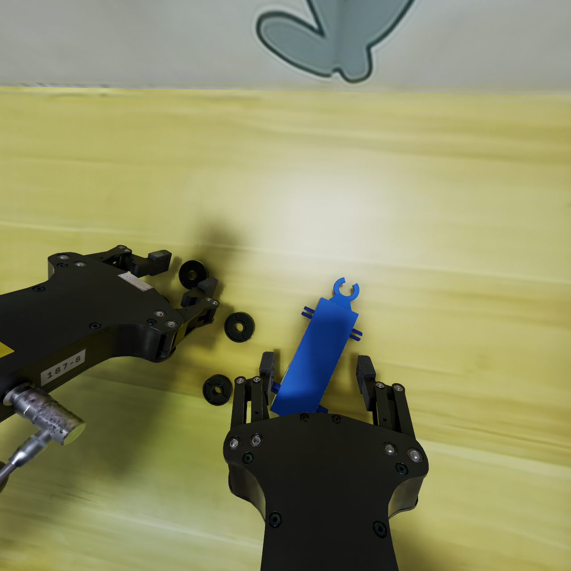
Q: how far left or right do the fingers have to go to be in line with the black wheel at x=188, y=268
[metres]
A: 0.11 m to the left
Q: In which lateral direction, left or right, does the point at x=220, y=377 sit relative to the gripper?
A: left
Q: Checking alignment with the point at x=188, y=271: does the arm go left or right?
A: left
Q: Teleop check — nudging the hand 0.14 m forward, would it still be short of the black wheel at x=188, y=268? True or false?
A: false
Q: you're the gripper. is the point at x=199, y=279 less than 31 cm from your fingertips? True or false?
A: true
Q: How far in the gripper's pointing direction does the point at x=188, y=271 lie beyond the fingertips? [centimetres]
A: 6 cm
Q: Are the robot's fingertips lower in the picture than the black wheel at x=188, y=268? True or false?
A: true
